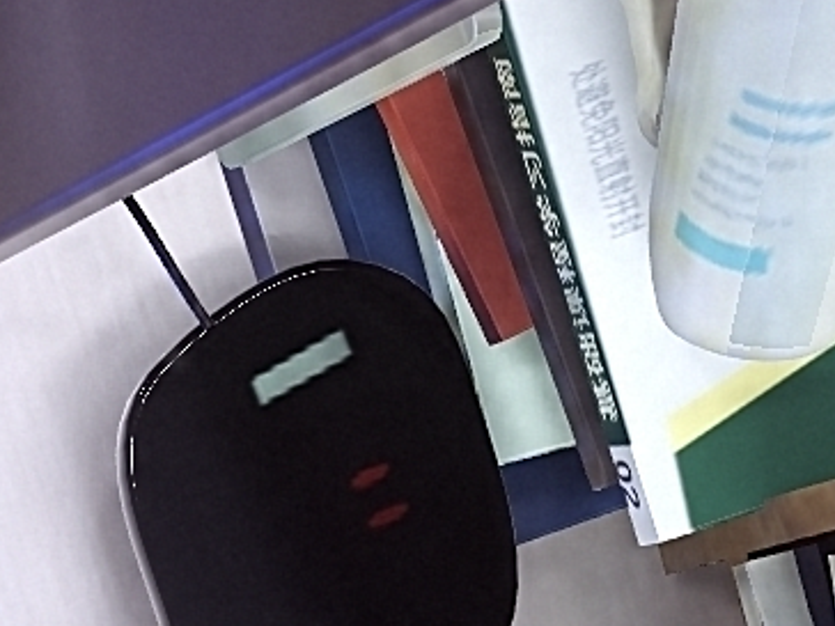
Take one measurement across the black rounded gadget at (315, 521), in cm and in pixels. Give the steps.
True size ~ 9.1 cm
Endpoints: (144, 578), (497, 461)
Apparent size = sqrt((497 - 144)**2 + (578 - 461)**2) = 372 px
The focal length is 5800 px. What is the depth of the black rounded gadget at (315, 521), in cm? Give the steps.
Distance = focal length * true size / apparent size = 5800 * 9.1 / 372 = 141.9 cm
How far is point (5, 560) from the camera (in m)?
1.343
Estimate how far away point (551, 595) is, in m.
1.397
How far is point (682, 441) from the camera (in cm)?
135.1
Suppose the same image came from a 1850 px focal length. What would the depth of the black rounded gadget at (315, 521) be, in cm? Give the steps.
Distance = focal length * true size / apparent size = 1850 * 9.1 / 372 = 45.3 cm
